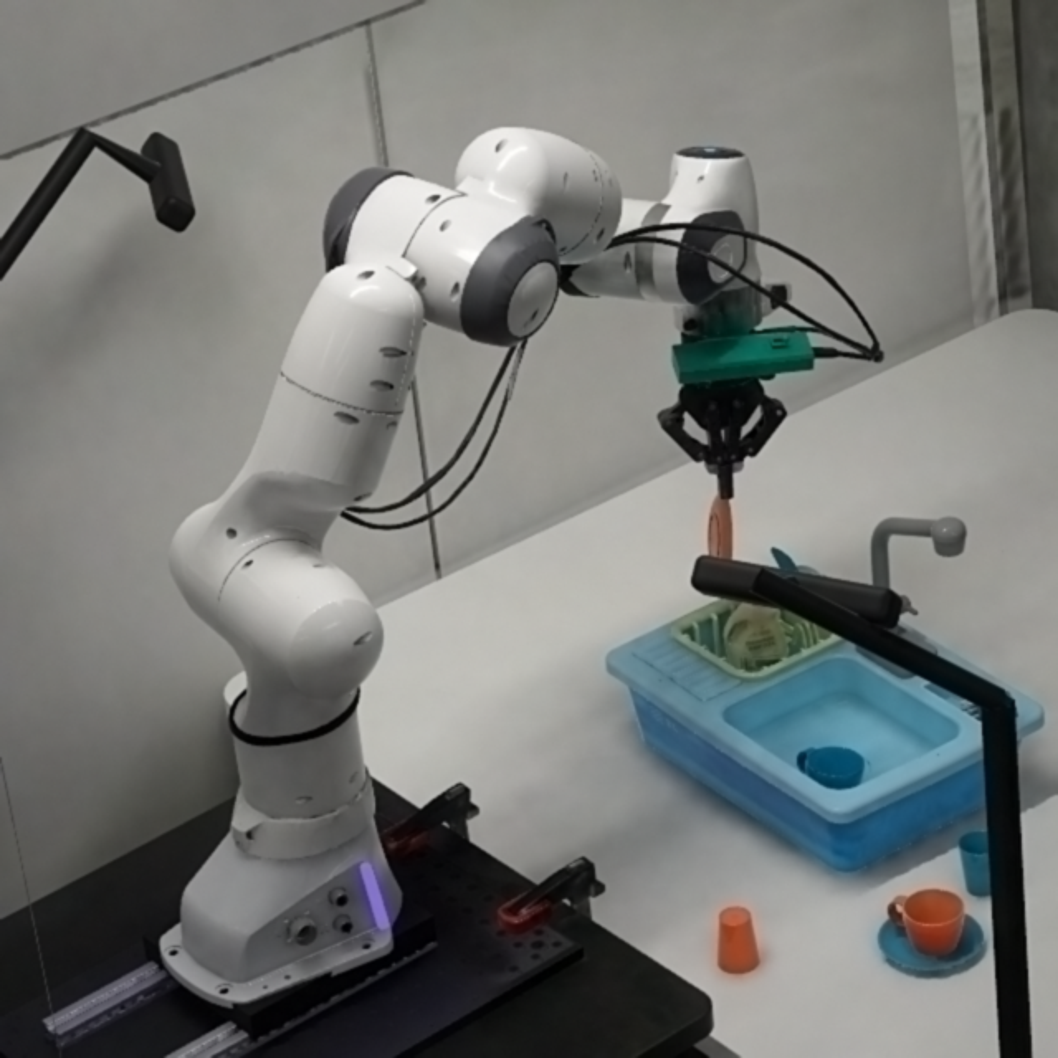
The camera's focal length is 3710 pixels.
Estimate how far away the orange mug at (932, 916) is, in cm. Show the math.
Real size ~ 6.5 cm
Endpoints: (912, 892), (956, 946)
Size in pixels = sqrt((956 - 912)**2 + (946 - 892)**2) = 70 px
Distance = focal length * real size / size in pixels = 3710 * 6.5 / 70 = 344.5 cm
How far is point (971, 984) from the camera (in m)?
3.433
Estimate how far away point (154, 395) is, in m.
3.833
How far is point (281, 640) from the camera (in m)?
3.087
